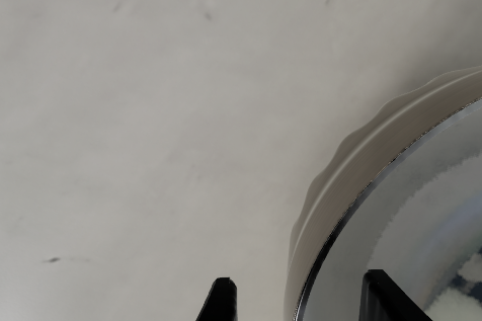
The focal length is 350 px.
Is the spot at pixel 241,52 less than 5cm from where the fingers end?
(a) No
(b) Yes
a

